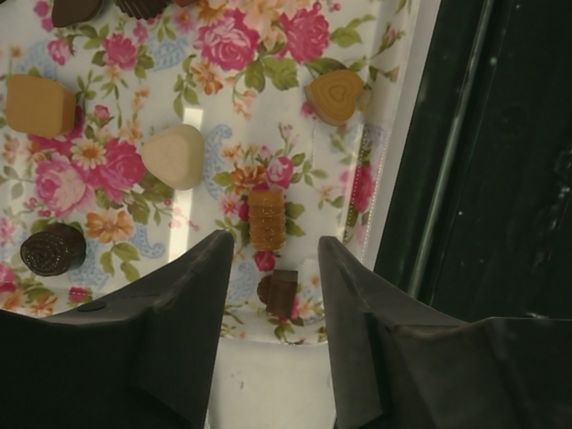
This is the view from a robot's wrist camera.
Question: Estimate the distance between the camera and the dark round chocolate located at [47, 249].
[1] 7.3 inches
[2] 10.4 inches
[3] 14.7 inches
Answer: 1

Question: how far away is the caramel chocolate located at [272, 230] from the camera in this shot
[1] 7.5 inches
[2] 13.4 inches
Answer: 1

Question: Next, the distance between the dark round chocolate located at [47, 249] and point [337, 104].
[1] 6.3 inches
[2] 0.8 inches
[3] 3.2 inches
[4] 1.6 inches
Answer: 1

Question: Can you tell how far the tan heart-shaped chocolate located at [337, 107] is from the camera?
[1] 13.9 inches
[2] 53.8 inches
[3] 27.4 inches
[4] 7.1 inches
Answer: 4

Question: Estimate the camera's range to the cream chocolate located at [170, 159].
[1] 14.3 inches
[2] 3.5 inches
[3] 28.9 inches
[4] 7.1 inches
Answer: 4

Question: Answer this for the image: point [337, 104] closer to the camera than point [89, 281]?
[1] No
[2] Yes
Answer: 2

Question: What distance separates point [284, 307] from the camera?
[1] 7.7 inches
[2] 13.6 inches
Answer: 1

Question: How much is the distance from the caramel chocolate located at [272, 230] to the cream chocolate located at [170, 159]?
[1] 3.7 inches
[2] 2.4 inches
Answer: 2

